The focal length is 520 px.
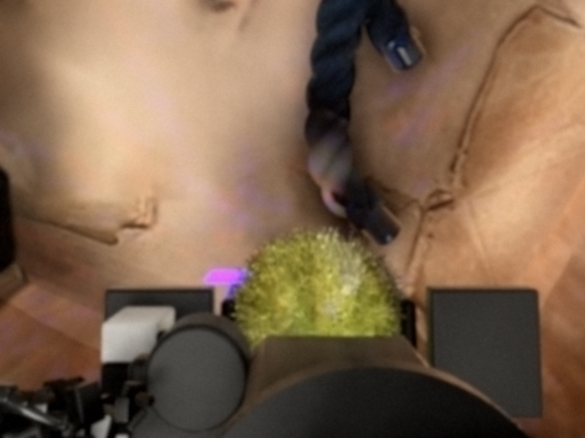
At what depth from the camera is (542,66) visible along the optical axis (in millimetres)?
196

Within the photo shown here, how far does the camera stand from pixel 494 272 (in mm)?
224

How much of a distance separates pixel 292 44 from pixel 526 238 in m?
0.126

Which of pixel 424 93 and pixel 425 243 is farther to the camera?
pixel 425 243

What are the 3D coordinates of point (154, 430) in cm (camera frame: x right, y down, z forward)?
(-2.5, 3.7, 9.6)

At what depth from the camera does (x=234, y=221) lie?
213 millimetres

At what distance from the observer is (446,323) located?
127 mm

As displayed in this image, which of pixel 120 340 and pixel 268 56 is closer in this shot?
pixel 120 340

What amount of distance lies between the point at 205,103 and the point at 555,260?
15.0 centimetres

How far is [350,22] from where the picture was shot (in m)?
0.169

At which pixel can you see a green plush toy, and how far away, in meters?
(303, 298), 0.131 meters

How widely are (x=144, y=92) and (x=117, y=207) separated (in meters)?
0.049

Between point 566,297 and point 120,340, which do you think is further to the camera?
point 566,297

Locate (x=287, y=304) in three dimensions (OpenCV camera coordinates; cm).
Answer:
(-0.1, 2.0, 13.1)

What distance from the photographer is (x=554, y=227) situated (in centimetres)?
21.7

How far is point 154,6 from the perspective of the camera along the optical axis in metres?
0.184

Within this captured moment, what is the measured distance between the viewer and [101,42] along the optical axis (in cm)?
18.8

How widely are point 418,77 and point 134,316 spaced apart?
0.455 ft
